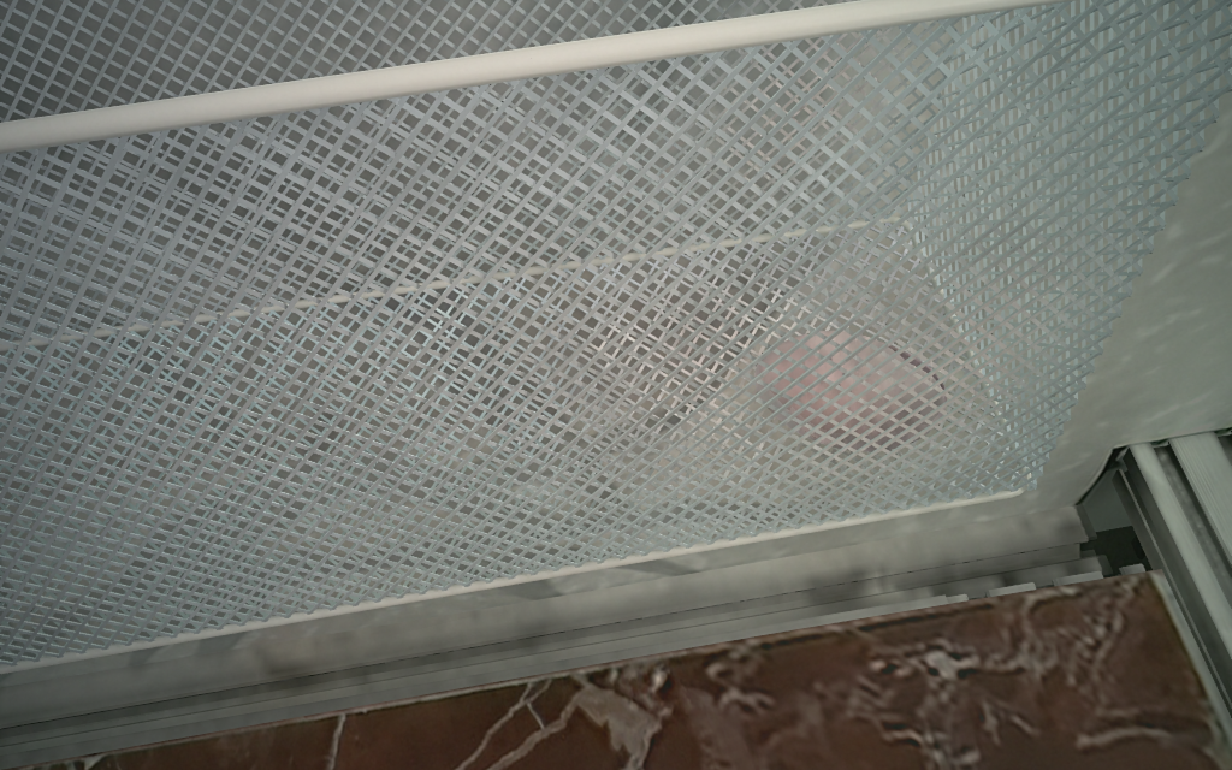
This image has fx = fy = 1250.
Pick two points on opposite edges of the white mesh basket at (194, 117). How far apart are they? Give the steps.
Actual span ≈ 22.6 cm
Opposite edges: (11, 336), (1106, 336)
Apparent span = 1106 − 11 = 1095 px
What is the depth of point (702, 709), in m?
0.501
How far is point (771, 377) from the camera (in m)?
0.333
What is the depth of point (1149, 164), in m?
0.217
